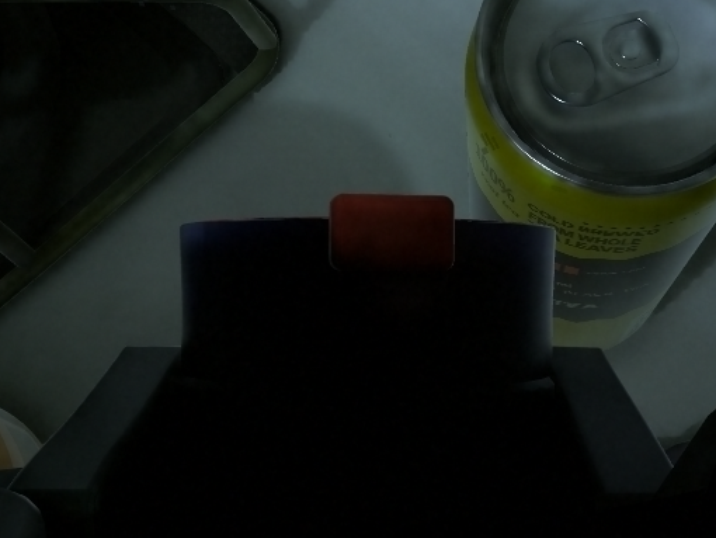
The distance from the camera to pixel (211, 82) is 36.6 cm.
Seen from the camera, the drink can @ (675, 25) lies at a depth of 18.0 cm.
Relative to the camera, the grate @ (17, 250) sits at a depth of 31.8 cm.
The grate @ (17, 250) and the drink can @ (675, 25) are 21.2 cm apart.
The camera is separated from pixel (673, 438) by 30.1 cm.
